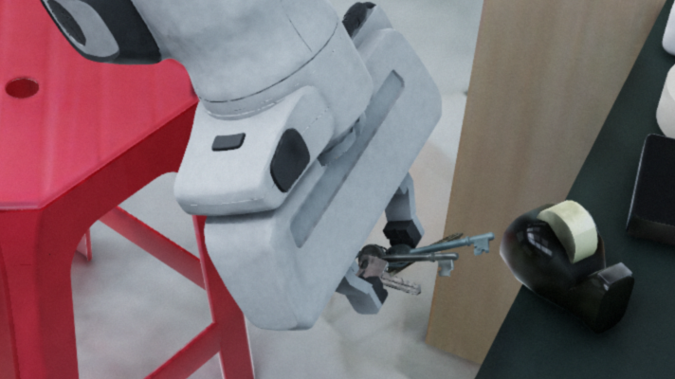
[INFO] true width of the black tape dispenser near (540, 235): 2.3 inches.
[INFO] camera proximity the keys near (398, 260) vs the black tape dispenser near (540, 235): The keys.
